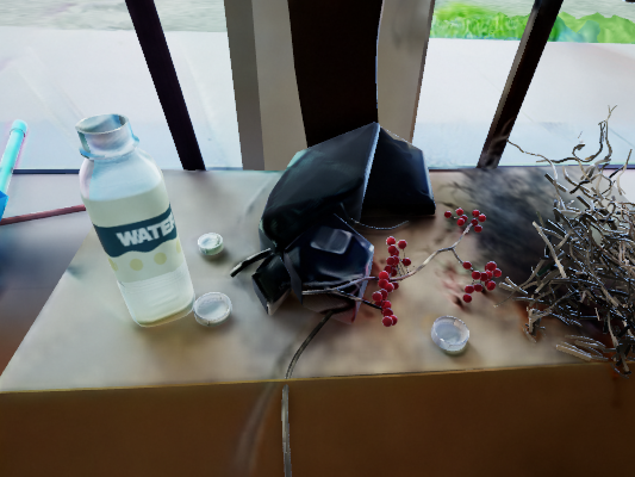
By my estimate, the water bottle at 131,229 is 13.7 inches from the camera.
From the spot at pixel 210,423 to the water bottle at 131,229 it is 7.2 inches.
Depth comparison of the black bag at 343,161 and the dark faceted block at 323,264: the farther is the black bag.
Ranking the spot at pixel 210,423 and the red berry branch at 393,253 by depth, the farther comes out as the red berry branch at 393,253.
Along the camera's viewing axis, the spot at pixel 543,433 is 15.7 inches out.
